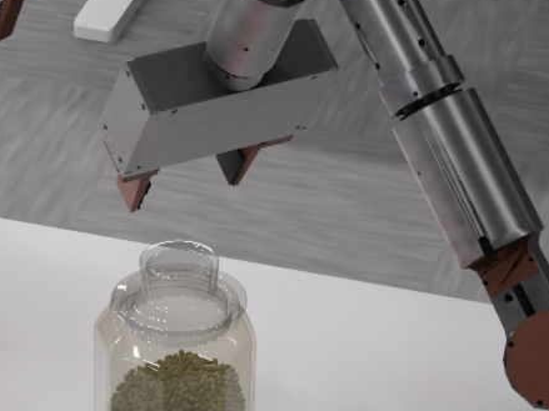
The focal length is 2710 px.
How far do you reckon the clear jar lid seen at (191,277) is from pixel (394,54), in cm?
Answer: 33
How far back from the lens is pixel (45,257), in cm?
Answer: 231
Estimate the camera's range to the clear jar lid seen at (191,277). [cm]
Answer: 195
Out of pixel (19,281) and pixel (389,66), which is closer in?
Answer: pixel (389,66)
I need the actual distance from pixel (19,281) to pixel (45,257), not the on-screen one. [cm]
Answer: 4
